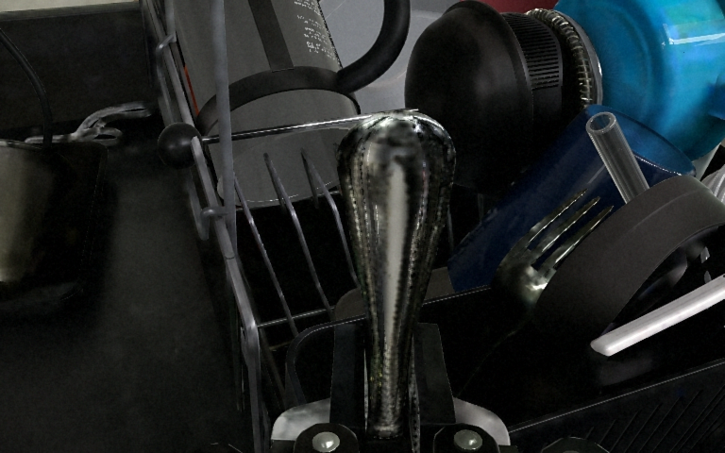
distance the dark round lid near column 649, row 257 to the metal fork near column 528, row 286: 5.0 cm
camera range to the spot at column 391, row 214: 12.4 cm
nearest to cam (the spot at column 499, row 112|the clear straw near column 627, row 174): the clear straw near column 627, row 174
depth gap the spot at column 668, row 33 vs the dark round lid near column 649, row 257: 9.5 cm
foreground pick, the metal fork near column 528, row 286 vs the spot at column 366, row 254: the spot at column 366, row 254
